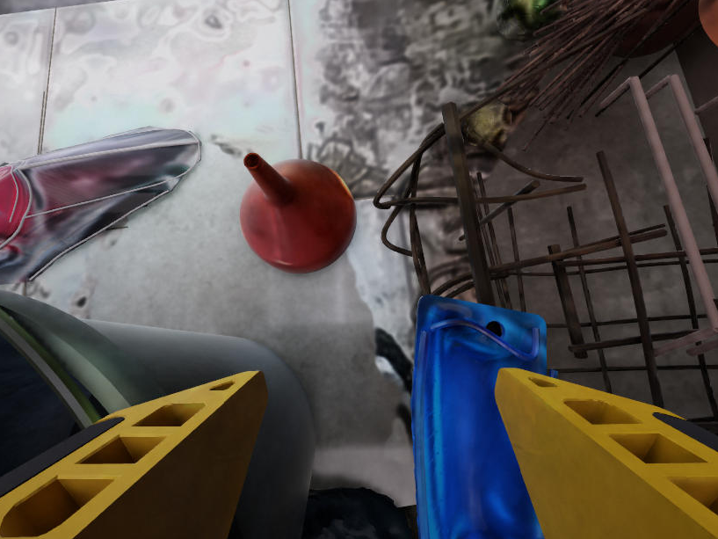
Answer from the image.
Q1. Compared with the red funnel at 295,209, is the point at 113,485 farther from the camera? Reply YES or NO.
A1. NO.

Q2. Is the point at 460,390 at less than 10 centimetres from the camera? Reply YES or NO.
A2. NO.

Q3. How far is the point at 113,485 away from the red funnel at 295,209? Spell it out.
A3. Twenty-seven centimetres.

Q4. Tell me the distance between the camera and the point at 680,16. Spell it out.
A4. Twenty-nine centimetres.

